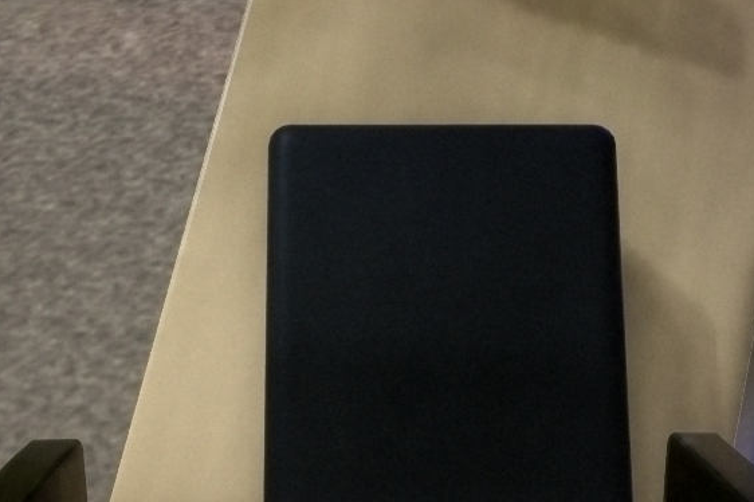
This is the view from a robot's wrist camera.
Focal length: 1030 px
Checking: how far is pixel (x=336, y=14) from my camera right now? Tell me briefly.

Measured from the camera, pixel (x=336, y=14) is 10.8 inches away.

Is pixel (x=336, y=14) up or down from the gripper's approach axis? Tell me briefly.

It's up in the gripper's frame.

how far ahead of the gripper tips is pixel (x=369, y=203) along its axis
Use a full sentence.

The axial distance from the jaws to pixel (x=369, y=203) is 2.2 inches.

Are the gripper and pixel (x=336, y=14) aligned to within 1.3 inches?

nope

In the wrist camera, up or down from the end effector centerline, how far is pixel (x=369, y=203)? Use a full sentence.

In the end effector's frame, pixel (x=369, y=203)'s up/down displacement from the approach line is 1.5 inches up.

